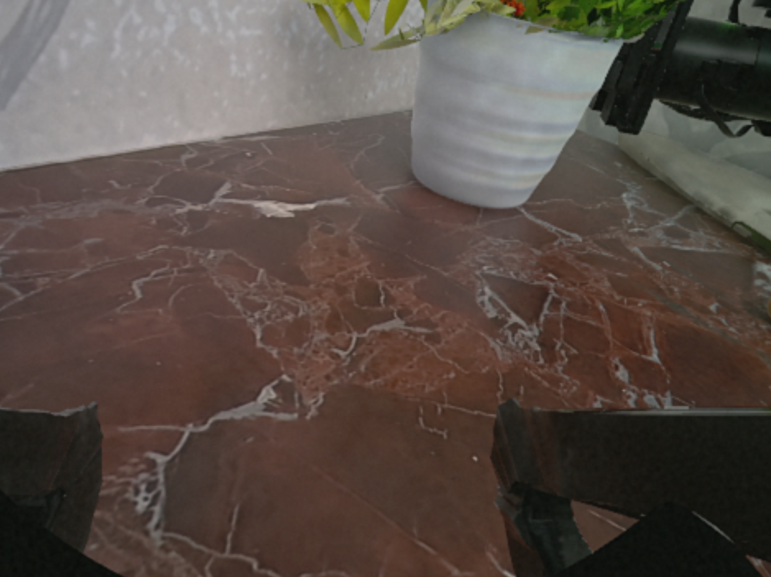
Determine the vertical component, in the gripper camera image, of the potted plant seen at (536, 87)'s offset from the gripper's pointing line.
up 10.1 centimeters
side-to-side offset of the potted plant seen at (536, 87) from fingertips
right 12.2 centimeters
How long is a straight line from the fingertips to pixel (577, 520)?
approx. 14.6 centimeters
does the gripper need to shift right to line up with pixel (574, 23)
Reply YES or NO.
YES
